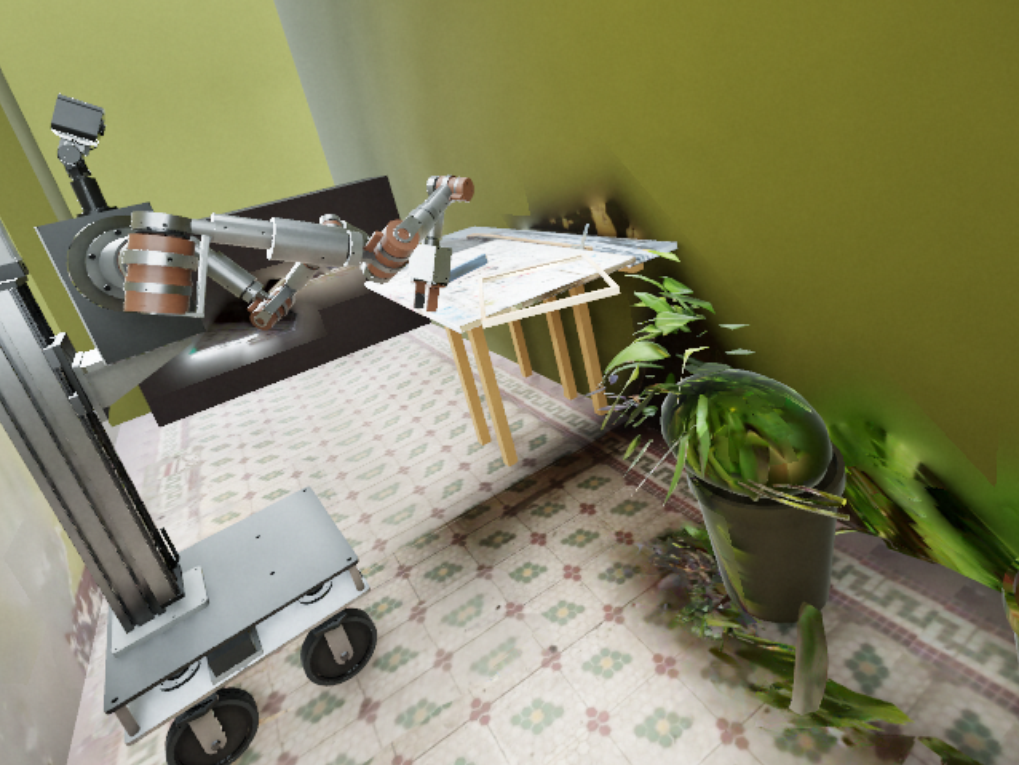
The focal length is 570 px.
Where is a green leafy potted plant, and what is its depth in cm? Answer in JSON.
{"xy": [754, 443], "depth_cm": 117.1}
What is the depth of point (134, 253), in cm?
84.9
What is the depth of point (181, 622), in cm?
129.7
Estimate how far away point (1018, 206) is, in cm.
105.9
